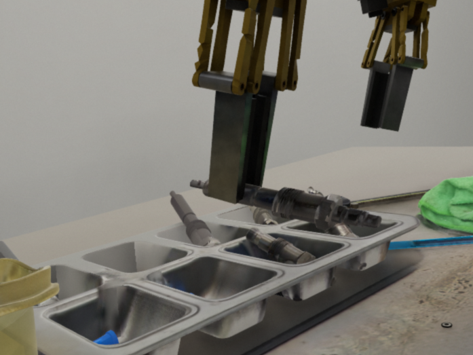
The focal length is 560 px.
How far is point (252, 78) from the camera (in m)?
0.33
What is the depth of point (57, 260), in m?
0.51
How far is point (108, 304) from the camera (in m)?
0.41
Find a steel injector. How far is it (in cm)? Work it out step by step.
Pixel: (324, 212)
Edge pixels: (243, 194), (380, 222)
Apparent span = √((380 − 243)² + (222 − 194)²) = 140 px
Real span ≈ 9.1 cm
Depth = focal length × real span ÷ apparent span = 560 × 9.1 ÷ 140 = 36.4 cm
